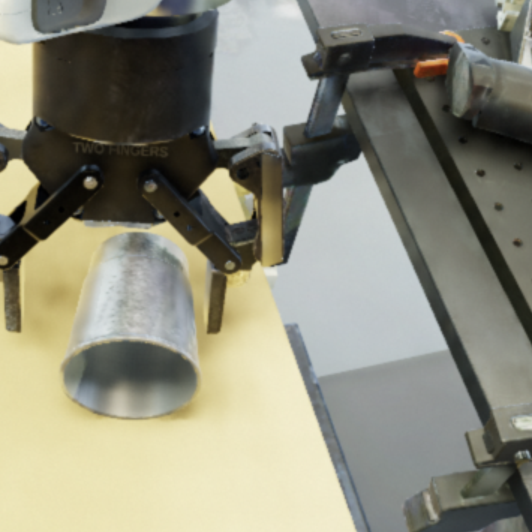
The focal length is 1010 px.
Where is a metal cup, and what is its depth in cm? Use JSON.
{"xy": [108, 337], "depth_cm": 43.1}
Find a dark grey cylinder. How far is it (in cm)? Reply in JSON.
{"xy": [486, 98], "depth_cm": 57.8}
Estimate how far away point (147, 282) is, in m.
0.457
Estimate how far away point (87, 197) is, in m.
0.432
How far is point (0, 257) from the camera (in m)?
0.447
